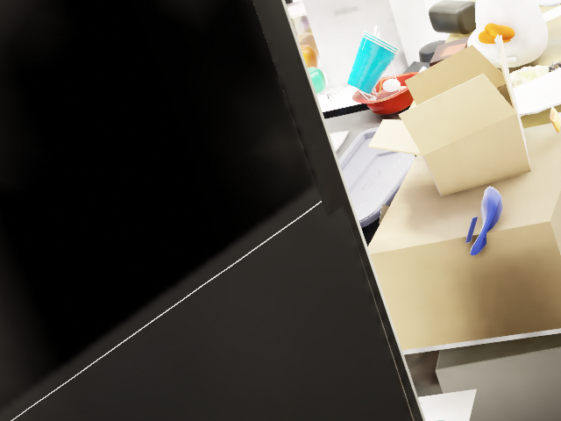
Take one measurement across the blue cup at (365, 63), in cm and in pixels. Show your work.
Physical size ≈ 13.0 cm
Opposite edges: (351, 85), (382, 39)
Size in the image = √((382 - 351)² + (85 - 39)²) = 55 px
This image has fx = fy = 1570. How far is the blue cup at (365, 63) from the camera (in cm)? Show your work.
Depth = focal length × physical size / size in the image = 1570 × 13.0 / 55 = 371.1 cm
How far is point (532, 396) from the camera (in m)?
2.574
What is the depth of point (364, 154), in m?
3.146
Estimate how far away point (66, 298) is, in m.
2.304
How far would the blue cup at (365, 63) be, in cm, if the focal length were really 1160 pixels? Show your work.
Depth = focal length × physical size / size in the image = 1160 × 13.0 / 55 = 274.2 cm
